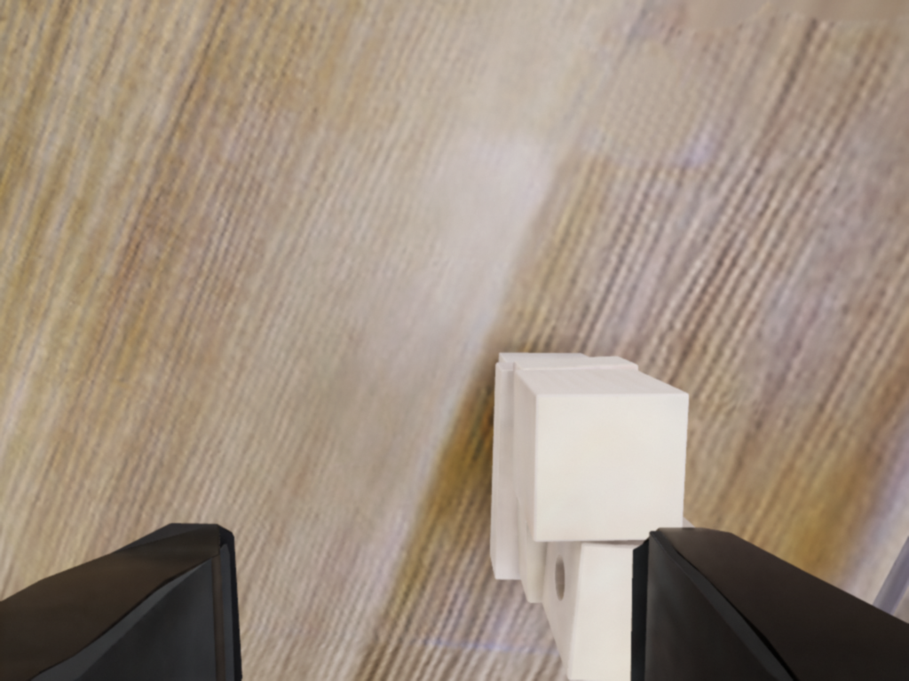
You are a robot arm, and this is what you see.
Question: How far in front of the end effector tip, along its axis, is the plain wooden cube at (x=579, y=423)?
(A) 18 millimeters (B) 53 millimeters (C) 25 millimeters (D) 37 millimeters
Answer: (D) 37 millimeters

Question: Homework: in the wrist camera image, how far above or below the gripper axis is the plain wooden cube at (x=579, y=423), in mm?
Answer: 16 millimeters up

Question: In order to align with the plain wooden cube at (x=579, y=423), should the arm translate left or right?
(A) left (B) right
Answer: (B) right

